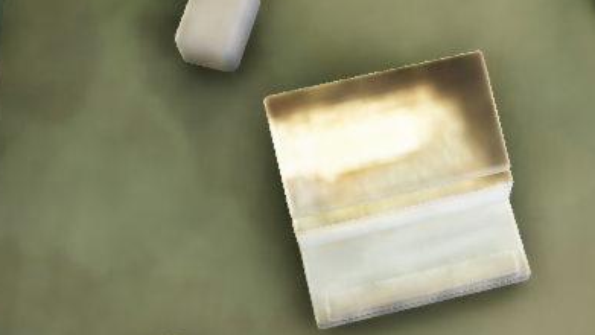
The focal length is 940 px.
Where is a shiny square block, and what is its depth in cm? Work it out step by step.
Position in the image: (375, 232)
Edge pixels: (372, 73), (427, 304)
Apparent size = sqrt((427 - 372)^2 + (304 - 73)^2) = 237 px
Real size: about 4.5 cm
Depth = focal length * real size / apparent size = 940 * 4.5 / 237 = 17.8 cm
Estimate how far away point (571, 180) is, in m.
0.195
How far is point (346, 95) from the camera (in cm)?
17.8
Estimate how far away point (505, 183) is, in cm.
18.0
